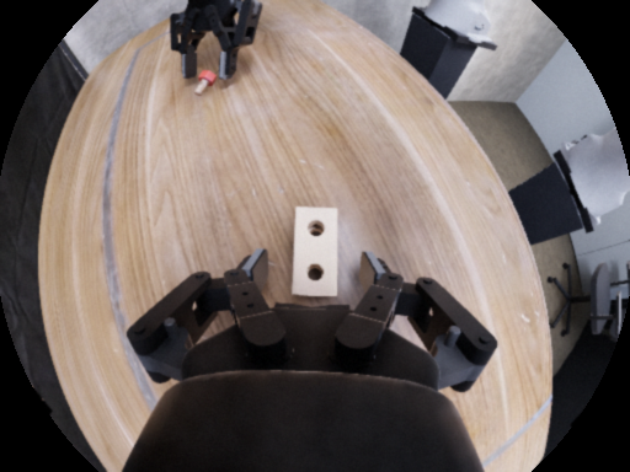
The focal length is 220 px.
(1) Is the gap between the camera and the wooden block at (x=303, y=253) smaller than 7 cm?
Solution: no
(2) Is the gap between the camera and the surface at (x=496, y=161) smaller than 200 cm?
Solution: yes
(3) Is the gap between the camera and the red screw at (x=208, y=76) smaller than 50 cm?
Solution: yes
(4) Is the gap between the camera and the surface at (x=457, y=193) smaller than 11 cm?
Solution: no
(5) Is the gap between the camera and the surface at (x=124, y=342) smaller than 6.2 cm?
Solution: no
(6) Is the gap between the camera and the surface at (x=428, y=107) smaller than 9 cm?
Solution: no
